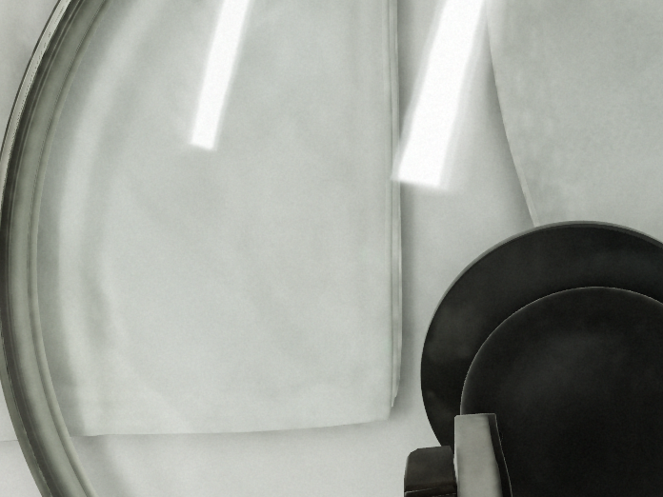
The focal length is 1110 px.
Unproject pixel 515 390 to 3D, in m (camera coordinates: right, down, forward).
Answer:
(0.031, 0.024, 0.184)

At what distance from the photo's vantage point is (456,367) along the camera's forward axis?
20.6cm

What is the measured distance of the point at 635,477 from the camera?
0.608 ft

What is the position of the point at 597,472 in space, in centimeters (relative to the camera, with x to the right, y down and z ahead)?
(4.5, 3.8, 18.5)

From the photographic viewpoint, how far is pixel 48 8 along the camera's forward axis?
24.2 centimetres

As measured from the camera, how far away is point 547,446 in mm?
185

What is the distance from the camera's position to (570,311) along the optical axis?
18.3cm

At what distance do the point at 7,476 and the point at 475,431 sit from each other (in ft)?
0.55

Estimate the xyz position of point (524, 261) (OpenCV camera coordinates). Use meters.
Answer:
(0.035, 0.002, 0.201)

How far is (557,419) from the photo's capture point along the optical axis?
0.18m

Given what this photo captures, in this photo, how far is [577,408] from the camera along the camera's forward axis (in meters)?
0.18

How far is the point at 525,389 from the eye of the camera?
7.22 inches

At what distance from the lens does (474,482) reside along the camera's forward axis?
0.14 m

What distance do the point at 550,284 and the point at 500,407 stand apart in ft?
0.09

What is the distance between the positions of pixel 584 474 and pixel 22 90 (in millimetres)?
132

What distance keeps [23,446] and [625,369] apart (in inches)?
5.36
